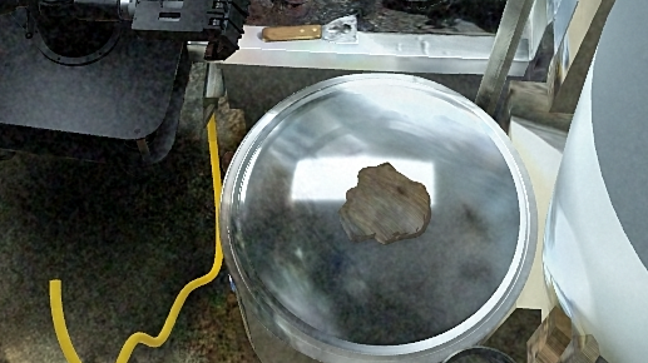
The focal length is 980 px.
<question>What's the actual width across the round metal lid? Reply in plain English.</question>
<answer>For the round metal lid, the width is 52 cm.</answer>
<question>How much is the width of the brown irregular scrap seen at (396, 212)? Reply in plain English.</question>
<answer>The brown irregular scrap seen at (396, 212) is approximately 16 cm in width.</answer>
